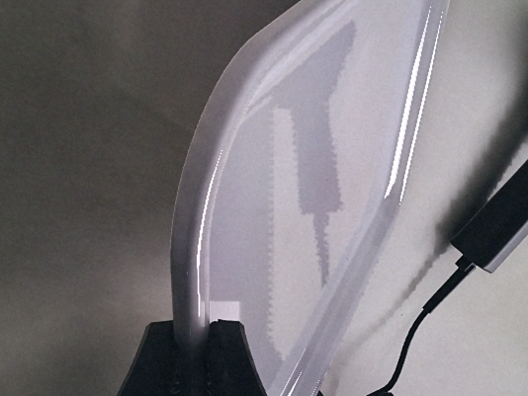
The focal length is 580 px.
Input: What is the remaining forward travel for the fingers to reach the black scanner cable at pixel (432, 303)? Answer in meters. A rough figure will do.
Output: Around 0.25 meters forward.
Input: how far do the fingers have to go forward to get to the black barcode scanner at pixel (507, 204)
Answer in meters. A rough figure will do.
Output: Close to 0.27 meters.
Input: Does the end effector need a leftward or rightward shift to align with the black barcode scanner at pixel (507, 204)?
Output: Right, as far as I can tell.
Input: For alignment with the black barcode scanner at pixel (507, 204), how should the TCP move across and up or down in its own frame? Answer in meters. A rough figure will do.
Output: Shift 0.22 meters to the right and 0.14 meters down.
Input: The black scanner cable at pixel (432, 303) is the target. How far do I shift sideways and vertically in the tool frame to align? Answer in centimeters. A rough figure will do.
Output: To line the gripper up with the black scanner cable at pixel (432, 303) in its own frame, it should move 18 centimeters to the right and 22 centimeters down.
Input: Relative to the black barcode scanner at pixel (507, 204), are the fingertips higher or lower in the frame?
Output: The fingertips are lower in the frame.
